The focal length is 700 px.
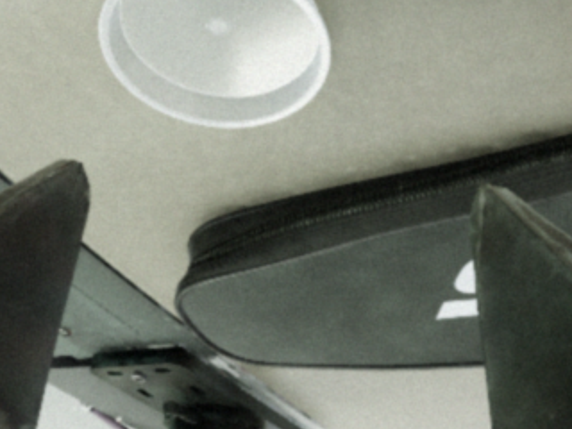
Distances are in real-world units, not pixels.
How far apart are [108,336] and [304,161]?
20.9 cm

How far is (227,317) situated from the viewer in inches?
11.51

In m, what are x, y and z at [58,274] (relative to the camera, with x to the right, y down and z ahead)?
(-0.046, 0.013, 0.137)

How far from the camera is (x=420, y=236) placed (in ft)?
0.827

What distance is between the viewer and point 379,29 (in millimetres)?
192

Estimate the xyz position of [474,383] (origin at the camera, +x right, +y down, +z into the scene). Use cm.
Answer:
(11.7, 10.7, 42.1)

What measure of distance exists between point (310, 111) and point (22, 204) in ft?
0.405

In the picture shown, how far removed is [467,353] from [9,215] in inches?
9.65

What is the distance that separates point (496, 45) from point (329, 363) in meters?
0.184

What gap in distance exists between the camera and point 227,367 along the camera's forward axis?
16.50 inches

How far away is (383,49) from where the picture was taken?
0.650 feet

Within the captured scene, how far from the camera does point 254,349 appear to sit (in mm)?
319

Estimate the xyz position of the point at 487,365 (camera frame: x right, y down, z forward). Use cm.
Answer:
(4.0, 3.1, 13.6)

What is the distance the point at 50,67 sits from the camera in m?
0.217

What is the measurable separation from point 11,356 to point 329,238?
0.150 metres

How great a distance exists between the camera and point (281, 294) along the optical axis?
10.91 inches

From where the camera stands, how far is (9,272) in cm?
11.3
